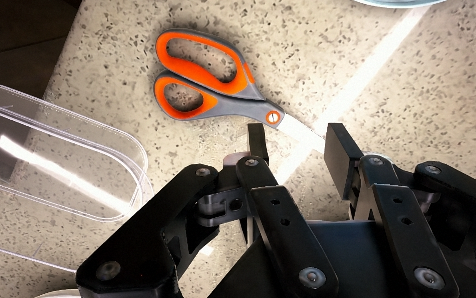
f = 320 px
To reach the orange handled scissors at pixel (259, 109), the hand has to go left.
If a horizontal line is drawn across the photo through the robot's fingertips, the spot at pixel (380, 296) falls below it.
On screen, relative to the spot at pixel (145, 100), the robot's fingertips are lower.
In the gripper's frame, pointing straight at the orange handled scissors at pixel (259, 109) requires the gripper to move down.
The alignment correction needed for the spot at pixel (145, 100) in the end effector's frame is 10.6 cm left and 1.9 cm down.
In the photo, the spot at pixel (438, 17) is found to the right of the gripper.
